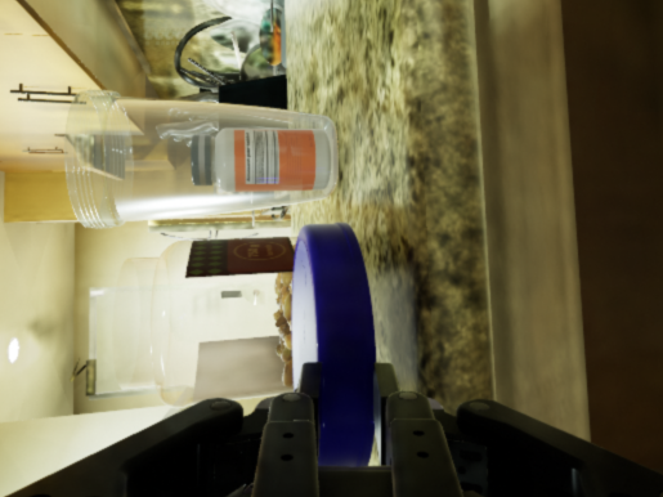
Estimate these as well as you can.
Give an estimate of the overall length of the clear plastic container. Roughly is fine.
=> About 0.18 m
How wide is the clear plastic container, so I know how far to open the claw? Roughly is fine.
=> About 0.08 m
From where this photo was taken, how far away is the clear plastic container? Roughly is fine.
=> About 0.33 m
